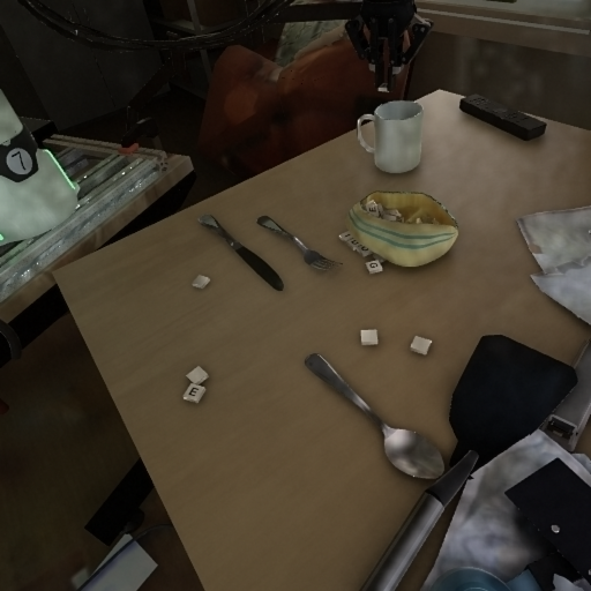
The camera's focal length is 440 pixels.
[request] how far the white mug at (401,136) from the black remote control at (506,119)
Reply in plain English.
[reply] Straight-line distance, the white mug at (401,136) to the black remote control at (506,119): 9.7 inches.
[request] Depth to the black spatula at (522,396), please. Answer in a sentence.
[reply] The black spatula at (522,396) lies at roughly 16.5 inches from the camera.
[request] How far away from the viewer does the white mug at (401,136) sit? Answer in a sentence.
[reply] The white mug at (401,136) appears at a camera distance of 29.0 inches.
